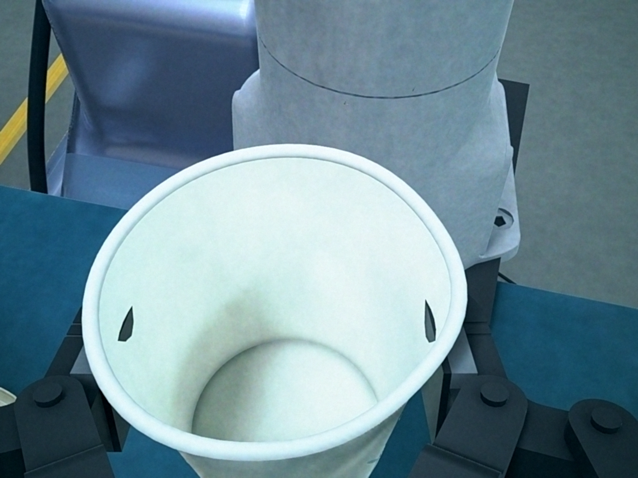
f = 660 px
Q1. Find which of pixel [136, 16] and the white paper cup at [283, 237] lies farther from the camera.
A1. pixel [136, 16]

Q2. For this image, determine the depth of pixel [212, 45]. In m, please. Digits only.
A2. 0.517

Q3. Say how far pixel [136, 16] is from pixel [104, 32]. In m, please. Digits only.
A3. 0.035

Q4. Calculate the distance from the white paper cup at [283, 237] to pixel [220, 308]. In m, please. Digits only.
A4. 0.029

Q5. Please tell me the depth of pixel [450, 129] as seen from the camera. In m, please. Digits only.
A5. 0.287

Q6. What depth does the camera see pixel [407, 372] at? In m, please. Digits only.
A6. 0.162

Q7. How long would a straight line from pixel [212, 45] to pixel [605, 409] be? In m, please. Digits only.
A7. 0.460

